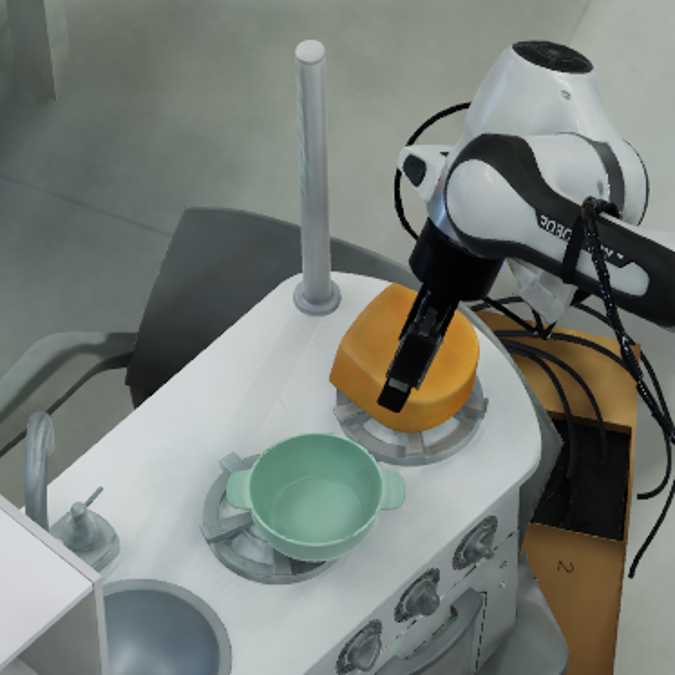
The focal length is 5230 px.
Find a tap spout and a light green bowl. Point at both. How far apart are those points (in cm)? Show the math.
Tap spout: at (35, 429), depth ≈ 448.0 cm
Light green bowl: at (339, 478), depth ≈ 459.0 cm
Offset across the image ≈ 26.9 cm
Depth offset = 459.0 - 448.0 = 11.0 cm
Straight-line distance = √(offset across the image² + depth offset²) = √(26.9² + 11.0²) = 29.1 cm
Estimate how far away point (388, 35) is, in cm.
601.4
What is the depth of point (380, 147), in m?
5.93
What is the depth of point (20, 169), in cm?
592.9
